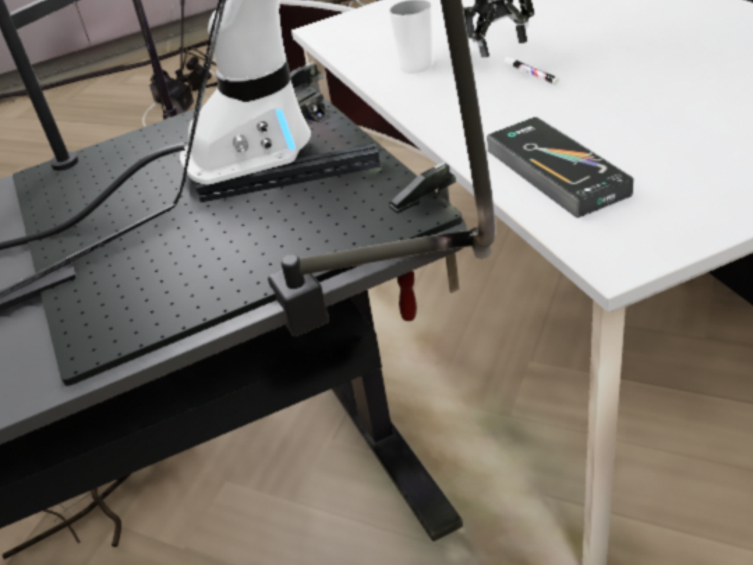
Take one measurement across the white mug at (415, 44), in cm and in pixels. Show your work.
Actual span: about 14.7 cm
Opposite edges: (408, 0), (420, 72)
Apparent span = sqrt((420 - 408)^2 + (72 - 0)^2) = 73 px
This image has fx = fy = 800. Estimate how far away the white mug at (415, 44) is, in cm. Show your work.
Distance = focal length * actual span / apparent span = 800 * 14.7 / 73 = 161.1 cm
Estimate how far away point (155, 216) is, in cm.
127.5
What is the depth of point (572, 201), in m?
1.156
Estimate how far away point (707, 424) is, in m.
1.700
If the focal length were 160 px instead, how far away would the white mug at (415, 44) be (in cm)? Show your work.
Distance = focal length * actual span / apparent span = 160 * 14.7 / 73 = 32.2 cm
